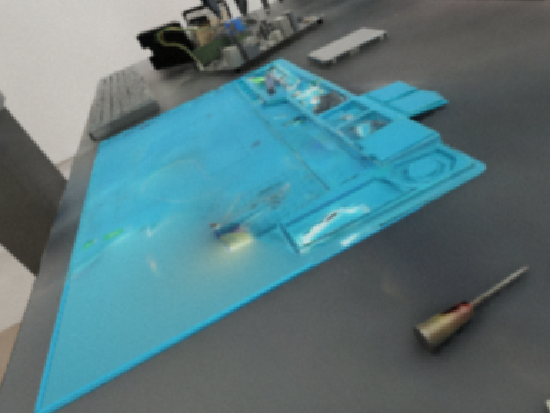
Q: Tell me the distance from the viewpoint to the point at (75,243). Use cm.
A: Its depth is about 37.9 cm.
Q: how far away is the blue silicone work mat @ (279,172) from the camera in this shot
Use cm.
A: Approximately 33.8 cm.
Q: Distance of the circuit board @ (212,57) relative to the blue silicone work mat @ (279,172) in cm?
A: The distance is about 51.6 cm.
Q: whats closer to the camera the dark grey keyboard @ (119,93) or the point at (449,75)
A: That would be the point at (449,75).
Q: Depth estimate for the circuit board @ (212,57), please. Use cm.
A: I'd say 77.0 cm.
Q: If I'm looking through this camera, how far away is the small screwdriver @ (427,333) in cm?
A: I'd say 15.9 cm.
